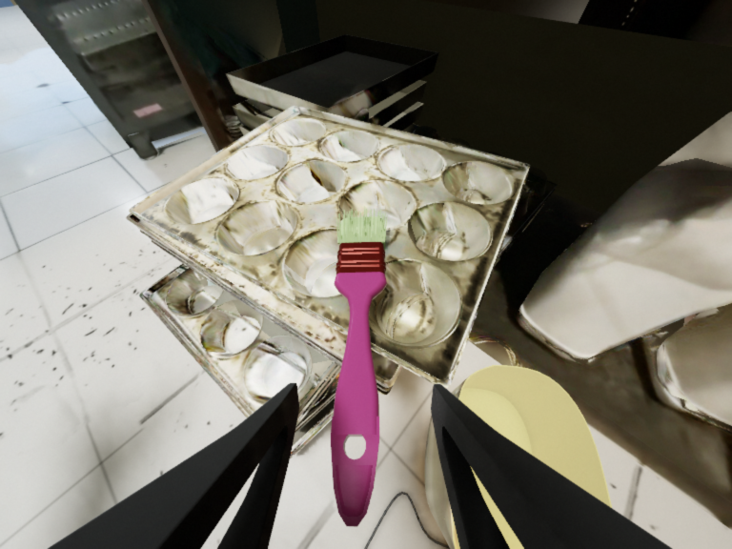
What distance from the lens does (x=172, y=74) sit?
740 mm

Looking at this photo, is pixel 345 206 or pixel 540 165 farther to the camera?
pixel 540 165

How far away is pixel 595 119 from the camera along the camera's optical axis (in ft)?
1.67

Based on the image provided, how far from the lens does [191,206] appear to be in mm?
288

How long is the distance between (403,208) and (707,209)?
27.6 centimetres

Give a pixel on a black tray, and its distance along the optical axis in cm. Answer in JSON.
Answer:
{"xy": [337, 86], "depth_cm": 56.0}

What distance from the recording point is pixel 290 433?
0.302 feet

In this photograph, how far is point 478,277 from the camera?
19.8 centimetres

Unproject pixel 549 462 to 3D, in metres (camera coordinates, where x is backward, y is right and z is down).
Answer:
(-0.272, 0.200, 0.205)

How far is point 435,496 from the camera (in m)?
0.28

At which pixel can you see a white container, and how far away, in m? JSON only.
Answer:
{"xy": [687, 201], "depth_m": 0.242}

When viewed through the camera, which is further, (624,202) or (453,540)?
(624,202)

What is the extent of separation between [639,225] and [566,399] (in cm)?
20.9

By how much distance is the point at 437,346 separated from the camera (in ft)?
0.55

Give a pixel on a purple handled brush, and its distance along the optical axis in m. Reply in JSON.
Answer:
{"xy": [351, 392], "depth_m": 0.135}

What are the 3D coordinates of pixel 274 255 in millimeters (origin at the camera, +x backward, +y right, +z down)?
(-219, -80, -16)

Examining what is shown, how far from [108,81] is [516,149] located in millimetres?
1097

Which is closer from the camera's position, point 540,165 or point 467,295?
point 467,295

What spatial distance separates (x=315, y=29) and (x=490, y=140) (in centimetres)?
66.1

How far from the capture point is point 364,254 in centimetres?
19.8
